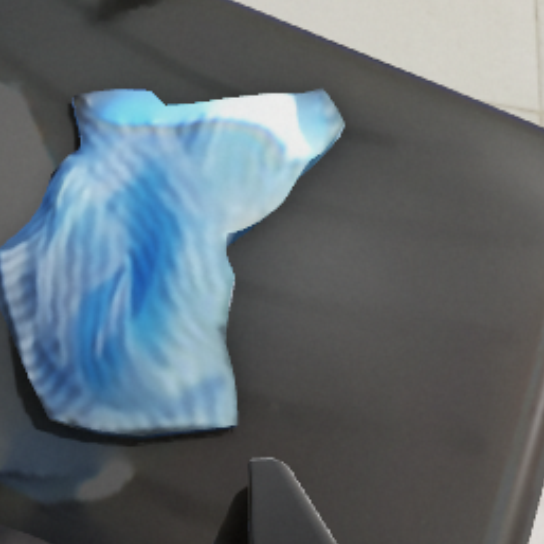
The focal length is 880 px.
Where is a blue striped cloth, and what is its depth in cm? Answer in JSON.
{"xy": [115, 221], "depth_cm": 35.0}
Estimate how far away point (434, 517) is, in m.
0.329
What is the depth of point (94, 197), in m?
0.353
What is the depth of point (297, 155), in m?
0.385
